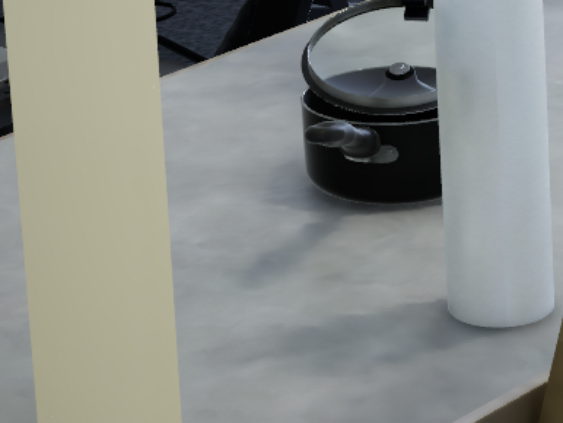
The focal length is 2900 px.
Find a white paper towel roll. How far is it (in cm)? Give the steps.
Pixel: (473, 156)
Edges: (439, 142), (548, 136)
Size in pixels = sqrt((548 - 439)**2 + (142 - 136)**2) = 109 px
Real size ~ 8.4 cm
Depth = focal length * real size / size in pixels = 2900 * 8.4 / 109 = 223.5 cm
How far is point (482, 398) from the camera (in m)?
2.13
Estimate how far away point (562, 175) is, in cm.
257.6
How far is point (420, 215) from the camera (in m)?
2.50
